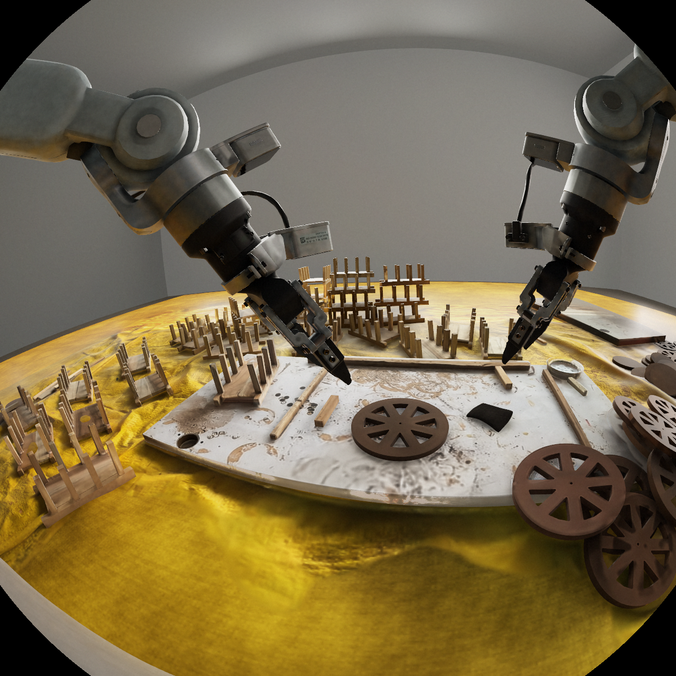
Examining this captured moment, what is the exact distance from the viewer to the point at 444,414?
0.368 meters

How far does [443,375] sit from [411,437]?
0.200 metres

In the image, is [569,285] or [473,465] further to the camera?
[473,465]

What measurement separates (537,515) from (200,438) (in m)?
0.426

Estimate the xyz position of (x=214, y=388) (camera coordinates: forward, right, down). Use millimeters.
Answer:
(510, -236, 96)

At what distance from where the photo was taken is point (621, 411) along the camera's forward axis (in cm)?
24.5

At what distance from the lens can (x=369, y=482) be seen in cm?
28.0

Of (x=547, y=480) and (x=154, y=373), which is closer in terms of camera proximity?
(x=547, y=480)

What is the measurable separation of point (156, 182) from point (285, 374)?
17.00 inches

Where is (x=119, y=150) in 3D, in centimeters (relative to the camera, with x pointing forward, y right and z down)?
(13.4, -15.9, -13.6)

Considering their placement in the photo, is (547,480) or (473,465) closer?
(547,480)

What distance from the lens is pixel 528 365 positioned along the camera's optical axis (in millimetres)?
466

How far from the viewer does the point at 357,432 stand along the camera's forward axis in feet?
1.161

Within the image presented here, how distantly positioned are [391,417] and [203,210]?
329mm

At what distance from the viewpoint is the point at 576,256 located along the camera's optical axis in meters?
0.201

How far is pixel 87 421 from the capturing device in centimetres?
39.6

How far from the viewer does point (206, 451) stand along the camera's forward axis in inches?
13.41
